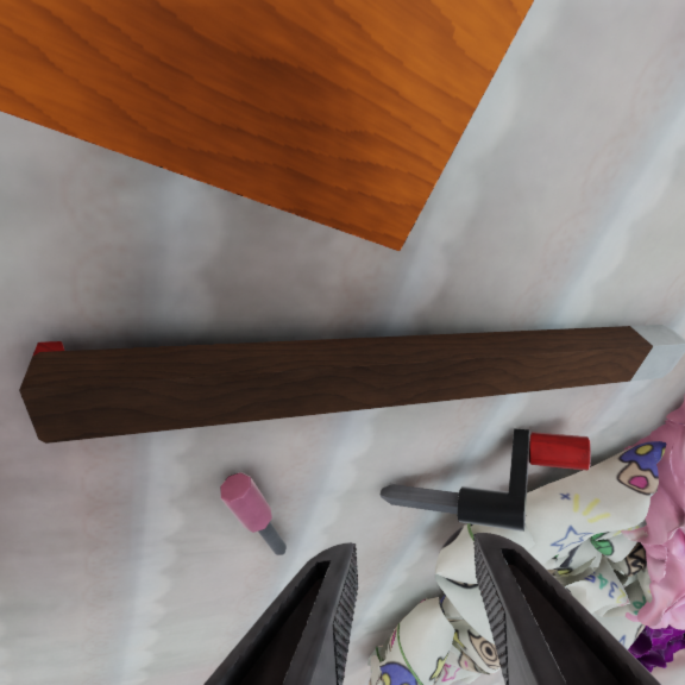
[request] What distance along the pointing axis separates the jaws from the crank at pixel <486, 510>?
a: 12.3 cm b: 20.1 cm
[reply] a
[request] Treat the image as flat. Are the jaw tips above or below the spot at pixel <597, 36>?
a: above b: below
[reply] b
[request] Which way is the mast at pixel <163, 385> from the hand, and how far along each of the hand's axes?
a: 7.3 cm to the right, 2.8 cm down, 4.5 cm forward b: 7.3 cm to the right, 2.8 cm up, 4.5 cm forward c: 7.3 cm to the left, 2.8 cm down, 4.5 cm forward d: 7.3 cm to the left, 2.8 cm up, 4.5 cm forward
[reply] d
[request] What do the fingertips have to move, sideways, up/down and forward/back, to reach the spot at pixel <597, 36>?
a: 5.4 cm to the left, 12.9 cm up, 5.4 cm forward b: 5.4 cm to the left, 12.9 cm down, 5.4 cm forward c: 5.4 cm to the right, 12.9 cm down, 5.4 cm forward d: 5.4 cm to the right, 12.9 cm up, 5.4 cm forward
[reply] d
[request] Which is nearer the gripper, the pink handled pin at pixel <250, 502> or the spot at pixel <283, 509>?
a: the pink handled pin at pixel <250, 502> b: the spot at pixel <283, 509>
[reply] a
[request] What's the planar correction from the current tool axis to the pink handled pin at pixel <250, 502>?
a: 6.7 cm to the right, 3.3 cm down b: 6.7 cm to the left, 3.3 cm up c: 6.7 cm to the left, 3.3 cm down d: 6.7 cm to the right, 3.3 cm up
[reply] c
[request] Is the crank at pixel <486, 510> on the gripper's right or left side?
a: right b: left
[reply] a
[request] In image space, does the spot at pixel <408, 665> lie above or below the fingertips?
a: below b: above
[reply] a
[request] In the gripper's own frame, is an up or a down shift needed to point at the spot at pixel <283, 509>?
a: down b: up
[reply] a
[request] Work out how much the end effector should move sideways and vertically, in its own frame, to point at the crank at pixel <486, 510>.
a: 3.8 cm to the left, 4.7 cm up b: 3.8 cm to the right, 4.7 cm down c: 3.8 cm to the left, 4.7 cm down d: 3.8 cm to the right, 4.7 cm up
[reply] b
